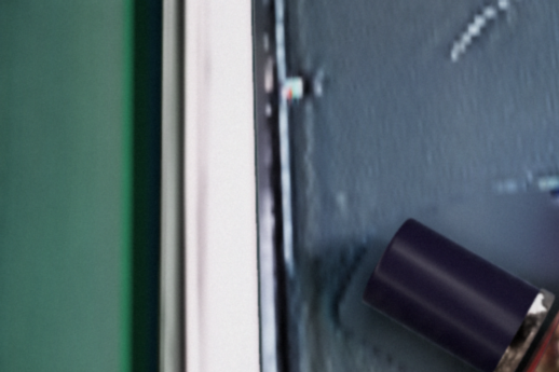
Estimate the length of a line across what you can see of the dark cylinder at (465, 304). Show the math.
True size ≈ 9.8 cm
Endpoints: (380, 256), (530, 342)
Apparent size = √((530 − 380)² + (342 − 256)²) = 173 px
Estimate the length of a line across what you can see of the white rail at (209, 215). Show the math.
True size ≈ 6.5 cm
Endpoints: (158, 215), (255, 215)
Apparent size = 255 − 158 = 97 px
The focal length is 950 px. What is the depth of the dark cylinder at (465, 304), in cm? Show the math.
Depth = focal length × true size ÷ apparent size = 950 × 9.8 ÷ 173 = 53.8 cm
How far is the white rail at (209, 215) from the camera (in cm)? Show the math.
Depth = focal length × true size ÷ apparent size = 950 × 6.5 ÷ 97 = 63.7 cm
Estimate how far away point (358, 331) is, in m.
0.605
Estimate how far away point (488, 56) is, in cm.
65.0
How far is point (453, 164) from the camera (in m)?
0.631
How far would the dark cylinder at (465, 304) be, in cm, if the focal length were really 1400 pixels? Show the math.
Depth = focal length × true size ÷ apparent size = 1400 × 9.8 ÷ 173 = 79.3 cm
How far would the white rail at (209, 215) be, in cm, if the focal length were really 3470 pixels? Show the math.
Depth = focal length × true size ÷ apparent size = 3470 × 6.5 ÷ 97 = 232.5 cm
